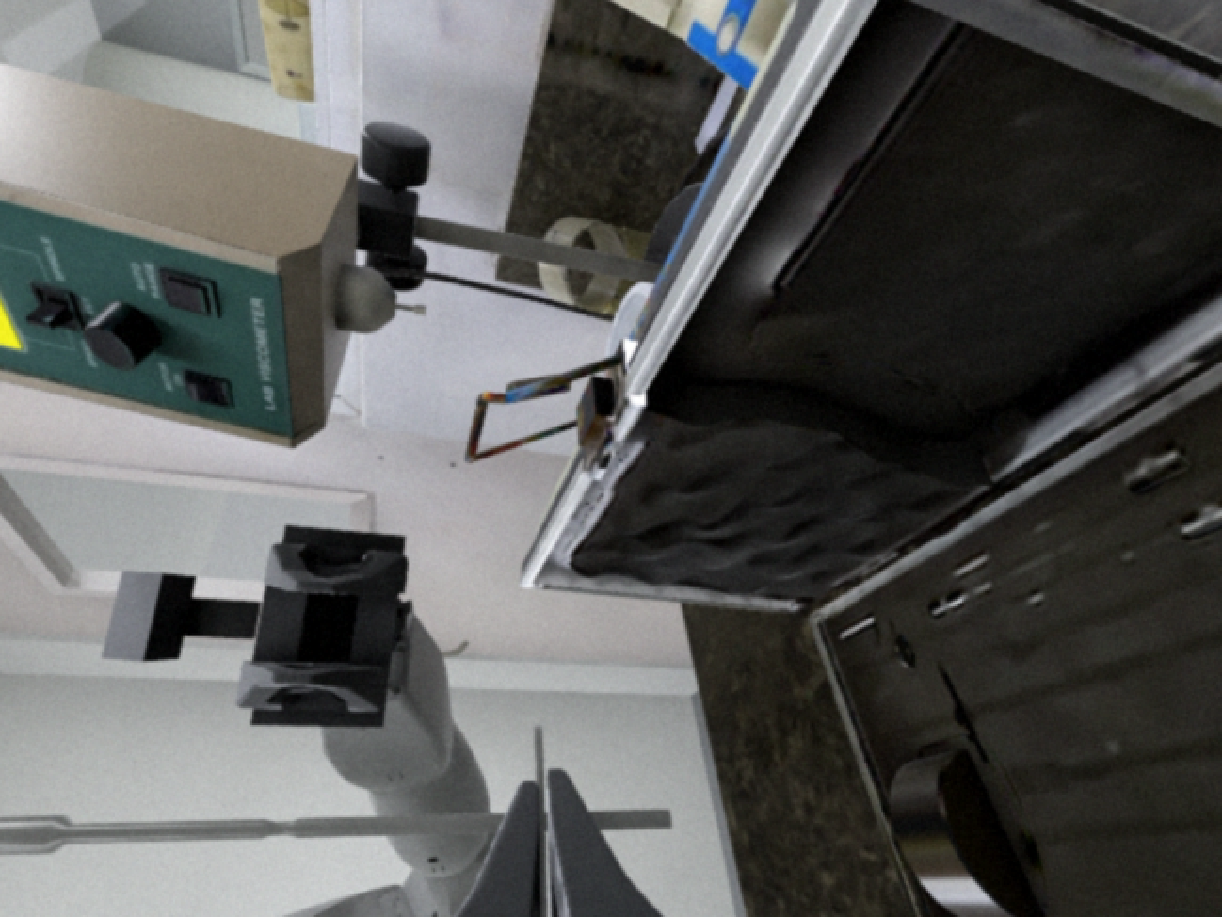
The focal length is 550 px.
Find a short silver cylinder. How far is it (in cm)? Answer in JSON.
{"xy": [963, 844], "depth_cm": 16.5}
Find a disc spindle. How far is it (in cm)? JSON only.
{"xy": [38, 838], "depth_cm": 10.3}
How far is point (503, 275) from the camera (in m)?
0.63
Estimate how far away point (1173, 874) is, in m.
0.13
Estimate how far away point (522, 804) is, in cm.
8.8
